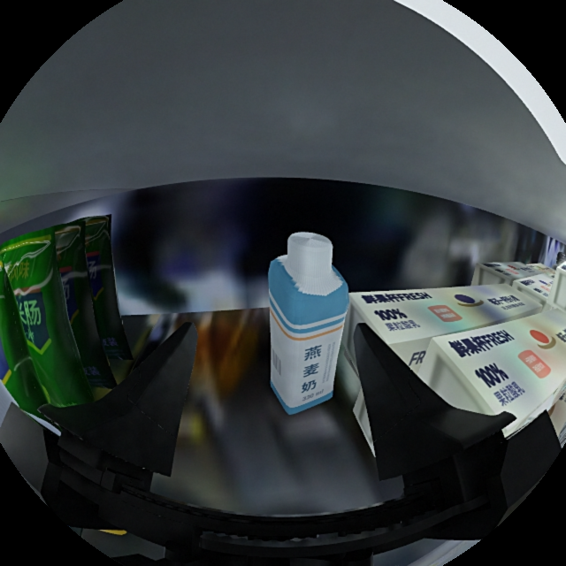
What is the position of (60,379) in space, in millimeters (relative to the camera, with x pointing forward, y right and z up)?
(106, -184, -80)

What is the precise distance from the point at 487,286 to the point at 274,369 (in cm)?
27.7

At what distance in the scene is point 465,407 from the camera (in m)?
0.08

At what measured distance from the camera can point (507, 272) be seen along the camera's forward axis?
0.809 feet

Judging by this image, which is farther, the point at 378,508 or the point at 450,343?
the point at 450,343

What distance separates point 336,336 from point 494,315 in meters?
0.15

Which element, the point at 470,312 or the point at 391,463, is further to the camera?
the point at 470,312

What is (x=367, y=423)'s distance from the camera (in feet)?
0.50

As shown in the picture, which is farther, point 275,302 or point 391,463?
point 275,302

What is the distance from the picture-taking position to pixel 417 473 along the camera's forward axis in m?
0.05

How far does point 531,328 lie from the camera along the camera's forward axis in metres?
0.11

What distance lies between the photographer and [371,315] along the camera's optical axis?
151 mm

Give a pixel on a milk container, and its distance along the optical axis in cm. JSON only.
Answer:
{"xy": [311, 315], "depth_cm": 14.4}

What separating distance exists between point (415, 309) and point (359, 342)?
0.310 ft

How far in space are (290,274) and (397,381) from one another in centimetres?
9.9

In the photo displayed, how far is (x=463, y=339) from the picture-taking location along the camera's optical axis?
0.375 feet

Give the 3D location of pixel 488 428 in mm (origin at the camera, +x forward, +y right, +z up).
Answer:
(31, 54, -38)

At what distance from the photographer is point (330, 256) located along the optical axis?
0.479 feet
